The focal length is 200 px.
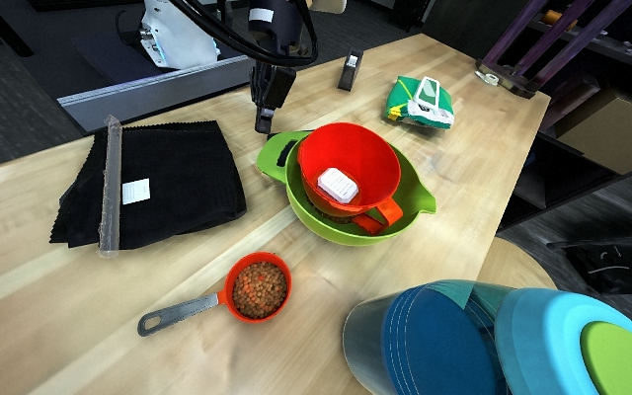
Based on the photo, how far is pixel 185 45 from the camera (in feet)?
1.66

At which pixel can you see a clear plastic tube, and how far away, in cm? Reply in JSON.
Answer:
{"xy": [108, 238], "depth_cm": 20.4}

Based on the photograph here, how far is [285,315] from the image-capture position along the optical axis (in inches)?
9.51

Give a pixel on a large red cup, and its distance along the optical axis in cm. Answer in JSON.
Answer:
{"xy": [370, 156], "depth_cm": 31.6}

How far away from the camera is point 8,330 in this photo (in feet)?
0.64

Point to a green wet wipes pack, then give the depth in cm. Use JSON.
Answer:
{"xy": [435, 104], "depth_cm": 49.7}

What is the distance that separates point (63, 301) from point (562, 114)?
71.75 inches

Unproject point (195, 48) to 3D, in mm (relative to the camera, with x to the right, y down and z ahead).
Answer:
(-317, -389, 519)

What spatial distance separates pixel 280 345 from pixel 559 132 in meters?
1.71

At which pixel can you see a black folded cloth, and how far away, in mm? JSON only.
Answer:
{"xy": [171, 190], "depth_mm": 268}

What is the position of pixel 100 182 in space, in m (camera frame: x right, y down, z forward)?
(-0.287, -0.020, 0.263)

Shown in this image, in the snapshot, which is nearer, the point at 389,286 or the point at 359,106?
the point at 389,286

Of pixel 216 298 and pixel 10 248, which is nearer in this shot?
pixel 216 298

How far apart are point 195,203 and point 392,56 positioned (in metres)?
0.84

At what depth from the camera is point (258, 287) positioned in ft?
0.81

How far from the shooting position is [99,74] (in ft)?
1.79

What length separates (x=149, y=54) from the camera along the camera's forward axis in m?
0.54

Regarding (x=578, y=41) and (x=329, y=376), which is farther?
(x=578, y=41)

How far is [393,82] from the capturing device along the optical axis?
0.62 metres

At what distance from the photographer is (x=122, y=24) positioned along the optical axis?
2.297 feet

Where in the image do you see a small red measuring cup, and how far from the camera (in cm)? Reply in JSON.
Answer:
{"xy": [261, 294], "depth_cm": 24.3}

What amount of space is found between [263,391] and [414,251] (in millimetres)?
266

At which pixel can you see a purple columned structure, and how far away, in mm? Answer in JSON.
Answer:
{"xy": [502, 73], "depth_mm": 770}
